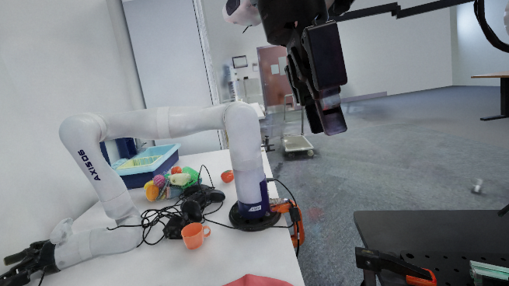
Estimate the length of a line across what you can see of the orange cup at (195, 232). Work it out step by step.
Actual size ≈ 6.2 cm
Edges: (192, 223), (201, 245)
Size in pixels = sqrt((201 - 192)^2 + (245 - 223)^2) = 24 px
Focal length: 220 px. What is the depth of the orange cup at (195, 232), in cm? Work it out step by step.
Depth = focal length * actual size / size in pixels = 220 * 6.2 / 24 = 56.8 cm
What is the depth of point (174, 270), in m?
0.519
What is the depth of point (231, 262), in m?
0.513
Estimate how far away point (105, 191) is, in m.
0.585
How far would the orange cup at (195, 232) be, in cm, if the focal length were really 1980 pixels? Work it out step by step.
Depth = focal length * actual size / size in pixels = 1980 * 6.2 / 24 = 511.5 cm
